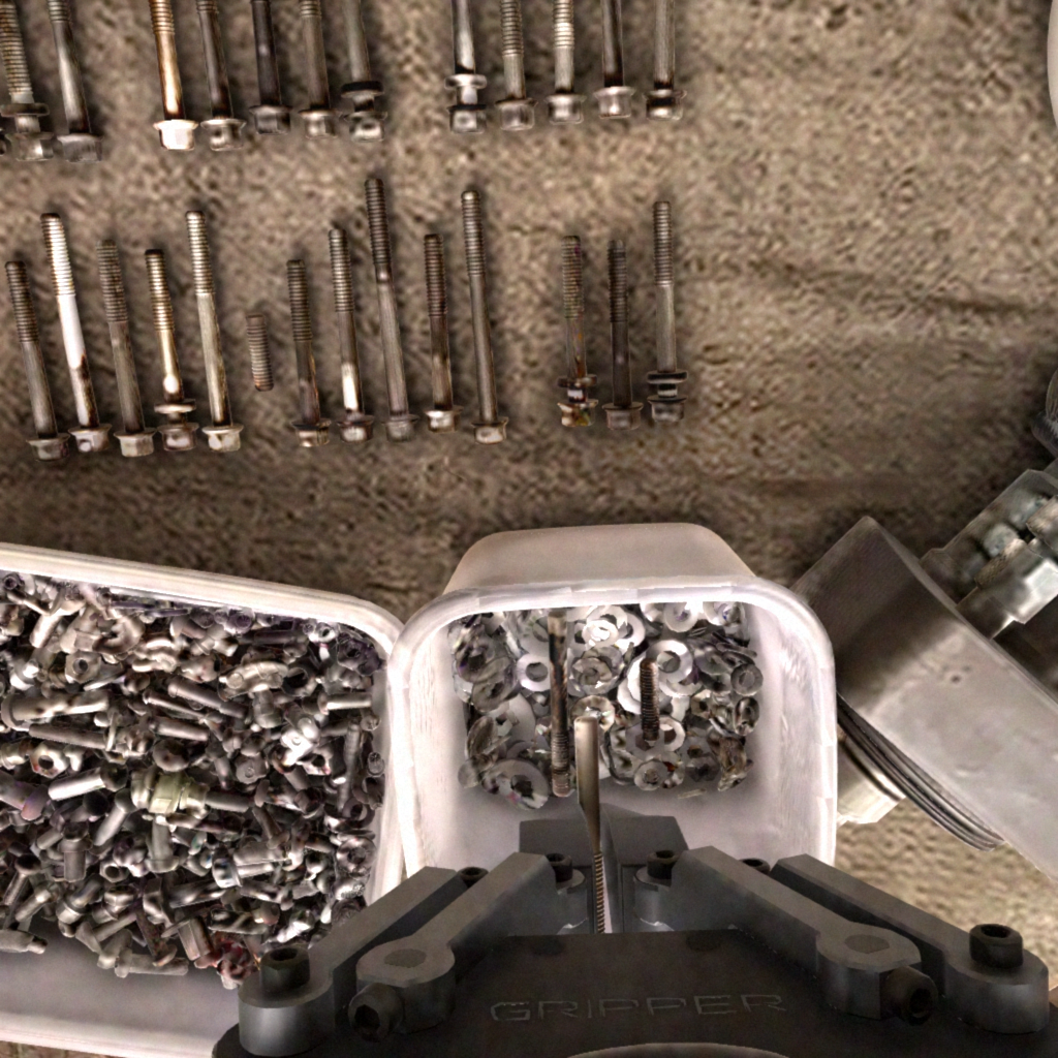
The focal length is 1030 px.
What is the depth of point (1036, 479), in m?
0.26
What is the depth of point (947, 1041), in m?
0.11
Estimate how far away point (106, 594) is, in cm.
26.4
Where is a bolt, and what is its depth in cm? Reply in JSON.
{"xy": [322, 120], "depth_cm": 25.0}
